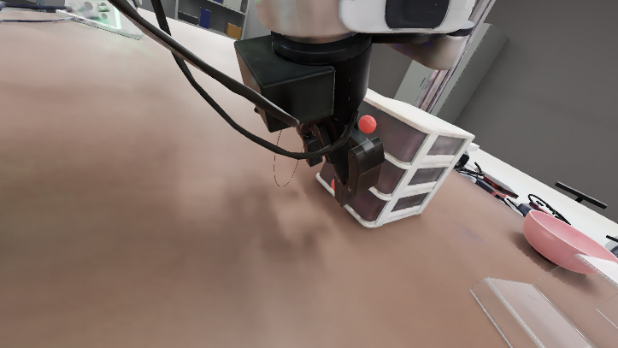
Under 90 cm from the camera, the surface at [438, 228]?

yes

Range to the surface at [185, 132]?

The surface at [185, 132] sits about 40.1 cm away.

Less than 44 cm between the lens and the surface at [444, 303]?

yes

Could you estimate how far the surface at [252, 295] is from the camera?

The depth is 20.4 cm.

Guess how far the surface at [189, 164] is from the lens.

I'd estimate 33.1 cm.

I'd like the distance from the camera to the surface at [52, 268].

Maybe 17.4 cm.

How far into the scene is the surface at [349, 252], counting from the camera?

I'd say 28.7 cm.

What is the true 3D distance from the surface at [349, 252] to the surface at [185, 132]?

About 31.7 cm.

